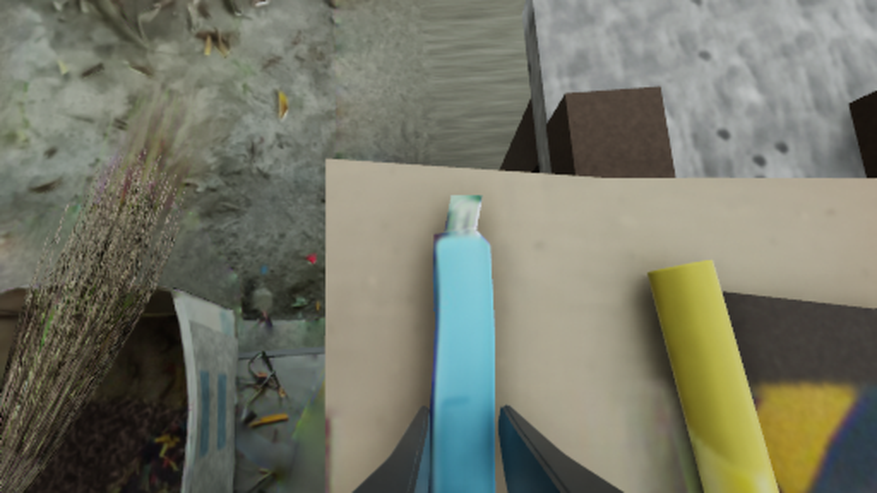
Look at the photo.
<question>Where is the long yellow strip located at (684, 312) left-right relative to the gripper fingers, and how far? Give it in meters. Roughly is fine. Positive means left.</question>
<answer>-0.07</answer>
<question>How far back from the lens is the long yellow strip? Give it in meters. Roughly is fine.</question>
<answer>0.11</answer>
